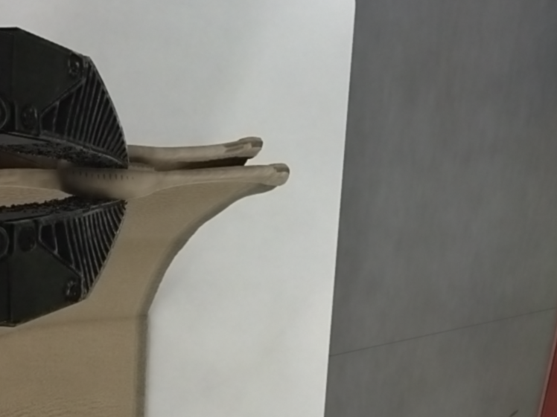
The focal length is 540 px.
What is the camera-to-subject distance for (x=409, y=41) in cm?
151.0

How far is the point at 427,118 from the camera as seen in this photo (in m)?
1.616

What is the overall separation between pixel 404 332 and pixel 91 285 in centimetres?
181.0

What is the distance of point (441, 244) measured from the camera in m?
1.797

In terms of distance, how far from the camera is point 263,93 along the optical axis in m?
0.557

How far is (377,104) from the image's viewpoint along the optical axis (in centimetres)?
153.5

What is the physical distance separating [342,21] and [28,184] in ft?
1.441

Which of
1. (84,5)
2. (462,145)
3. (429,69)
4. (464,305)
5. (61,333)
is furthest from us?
(464,305)

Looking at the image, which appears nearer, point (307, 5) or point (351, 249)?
point (307, 5)

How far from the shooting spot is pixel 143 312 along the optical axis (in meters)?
0.572

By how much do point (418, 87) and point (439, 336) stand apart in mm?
917

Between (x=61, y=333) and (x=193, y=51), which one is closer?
(x=193, y=51)

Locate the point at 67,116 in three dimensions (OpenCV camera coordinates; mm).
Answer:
(-57, -25, 149)

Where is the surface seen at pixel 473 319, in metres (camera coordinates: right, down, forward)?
(0.725, 0.416, 1.977)

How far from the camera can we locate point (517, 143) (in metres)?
1.790

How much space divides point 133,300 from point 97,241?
37.3 centimetres

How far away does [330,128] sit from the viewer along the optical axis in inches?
23.58

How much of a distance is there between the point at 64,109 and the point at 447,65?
5.229 ft

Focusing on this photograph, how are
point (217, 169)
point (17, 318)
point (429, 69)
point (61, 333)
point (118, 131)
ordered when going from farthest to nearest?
point (429, 69)
point (61, 333)
point (217, 169)
point (118, 131)
point (17, 318)

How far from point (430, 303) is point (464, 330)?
0.226 m

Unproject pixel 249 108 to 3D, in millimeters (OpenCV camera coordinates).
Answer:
(-29, -104, 557)

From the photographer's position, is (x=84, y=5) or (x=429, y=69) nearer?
(x=84, y=5)

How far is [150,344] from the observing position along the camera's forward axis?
603mm
